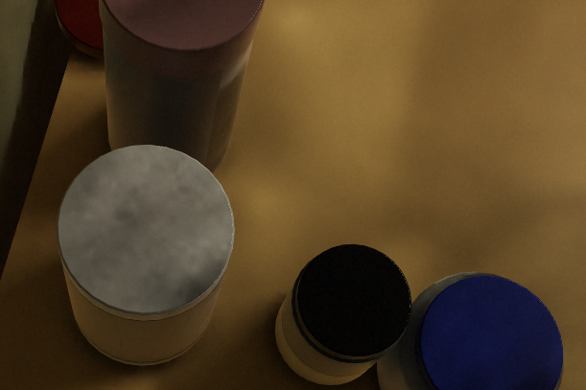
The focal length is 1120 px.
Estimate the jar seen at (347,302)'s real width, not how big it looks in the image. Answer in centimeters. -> about 6.1 cm
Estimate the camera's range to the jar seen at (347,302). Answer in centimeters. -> about 57.3 cm
